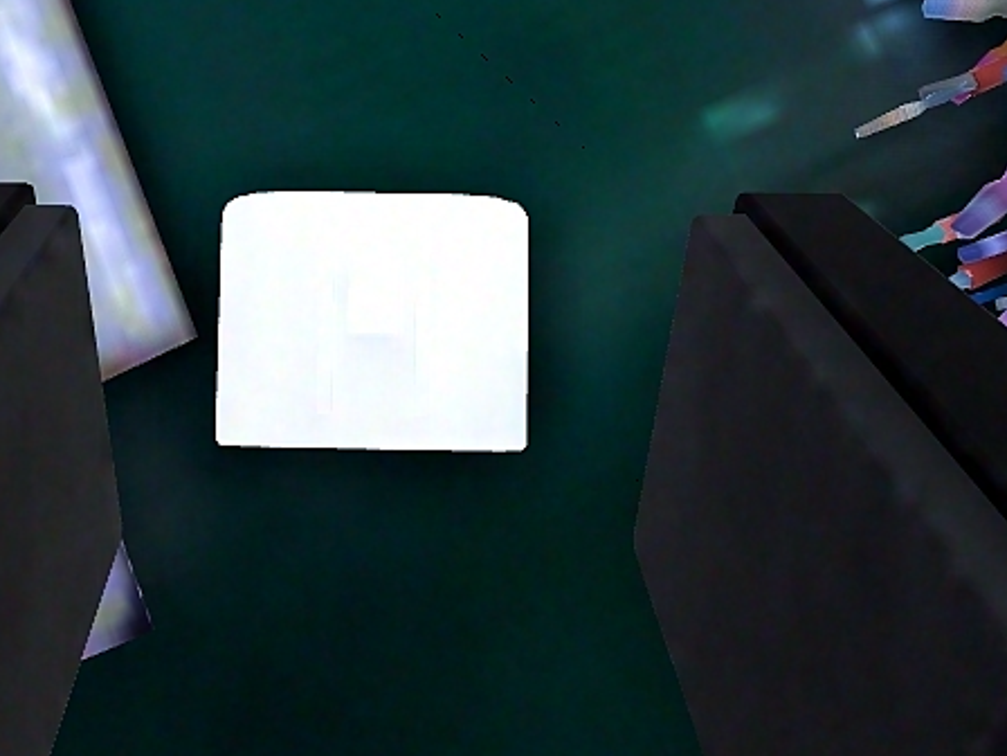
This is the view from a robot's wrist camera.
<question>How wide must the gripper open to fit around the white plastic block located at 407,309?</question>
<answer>The true width of the white plastic block located at 407,309 is 2.8 cm.</answer>
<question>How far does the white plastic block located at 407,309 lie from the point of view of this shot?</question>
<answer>The distance from the camera to the white plastic block located at 407,309 is 8.9 cm.</answer>
